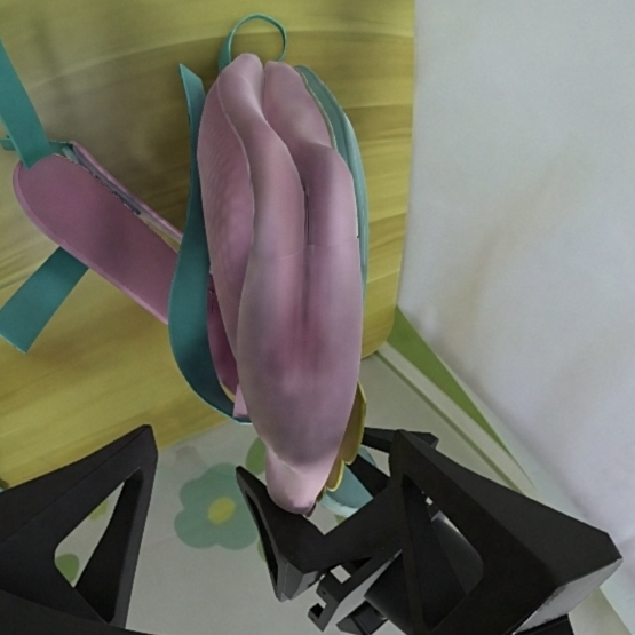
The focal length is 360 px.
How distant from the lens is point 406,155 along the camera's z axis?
1.297 ft

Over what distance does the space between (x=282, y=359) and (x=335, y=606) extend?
0.383ft

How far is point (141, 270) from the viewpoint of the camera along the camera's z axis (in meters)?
0.176

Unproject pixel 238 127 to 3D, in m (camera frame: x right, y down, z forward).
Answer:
(-0.018, -0.047, 0.079)

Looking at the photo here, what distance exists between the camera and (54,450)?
0.349 m

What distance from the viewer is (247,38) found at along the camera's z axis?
9.31 inches

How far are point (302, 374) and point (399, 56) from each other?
1.270 feet

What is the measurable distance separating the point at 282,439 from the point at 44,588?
0.065 metres

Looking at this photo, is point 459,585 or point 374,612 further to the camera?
point 374,612

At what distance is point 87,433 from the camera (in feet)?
1.203

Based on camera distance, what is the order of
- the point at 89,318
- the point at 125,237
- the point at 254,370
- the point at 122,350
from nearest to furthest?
1. the point at 254,370
2. the point at 125,237
3. the point at 89,318
4. the point at 122,350

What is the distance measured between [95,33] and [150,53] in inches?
1.85

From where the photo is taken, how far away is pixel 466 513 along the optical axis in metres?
0.063

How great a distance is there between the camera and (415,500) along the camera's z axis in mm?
96

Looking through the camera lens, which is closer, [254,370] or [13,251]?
[254,370]

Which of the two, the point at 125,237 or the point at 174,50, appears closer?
the point at 125,237

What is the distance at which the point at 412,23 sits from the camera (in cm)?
29.4

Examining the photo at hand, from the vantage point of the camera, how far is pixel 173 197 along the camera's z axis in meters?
0.286

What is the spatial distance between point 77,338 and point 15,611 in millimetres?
340

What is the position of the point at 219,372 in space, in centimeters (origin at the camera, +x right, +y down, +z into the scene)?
(-6.4, 3.6, 22.8)

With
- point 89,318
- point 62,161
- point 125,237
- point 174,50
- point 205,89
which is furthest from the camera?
point 89,318

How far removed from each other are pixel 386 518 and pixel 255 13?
361 mm

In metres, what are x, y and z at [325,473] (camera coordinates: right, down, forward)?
(0.004, 0.054, 0.118)
